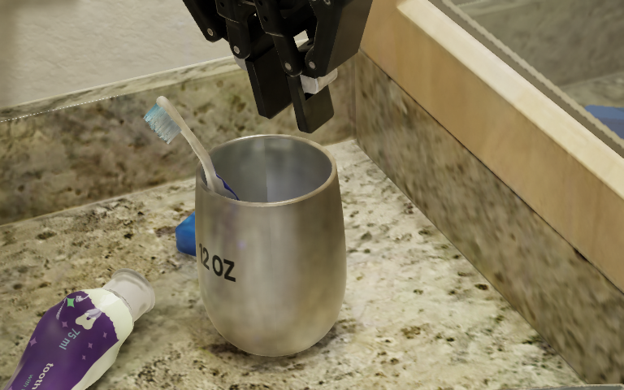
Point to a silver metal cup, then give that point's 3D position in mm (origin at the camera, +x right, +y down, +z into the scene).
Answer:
(253, 276), at (-32, 45, 906)

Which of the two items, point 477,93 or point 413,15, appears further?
point 413,15

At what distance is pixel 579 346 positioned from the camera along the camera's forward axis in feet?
3.01

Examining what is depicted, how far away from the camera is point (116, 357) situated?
95.6 cm

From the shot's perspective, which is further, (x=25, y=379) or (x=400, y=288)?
(x=400, y=288)

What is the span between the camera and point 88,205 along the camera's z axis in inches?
43.37

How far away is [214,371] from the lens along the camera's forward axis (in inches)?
37.07

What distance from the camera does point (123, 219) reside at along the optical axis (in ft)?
3.56

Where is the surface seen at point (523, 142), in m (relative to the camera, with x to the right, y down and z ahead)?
(0.118, -0.029, 0.918)

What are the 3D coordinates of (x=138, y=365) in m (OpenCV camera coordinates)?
(-0.100, 0.098, 0.949)

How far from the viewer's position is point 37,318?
3.257 ft

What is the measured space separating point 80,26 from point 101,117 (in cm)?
6.1

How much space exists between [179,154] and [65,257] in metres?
0.12

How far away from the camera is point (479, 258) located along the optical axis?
1.01 m

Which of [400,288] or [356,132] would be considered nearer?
[400,288]

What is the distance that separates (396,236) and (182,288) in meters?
0.14

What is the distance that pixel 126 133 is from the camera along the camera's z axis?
108.9 centimetres

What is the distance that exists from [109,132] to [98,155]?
0.02m
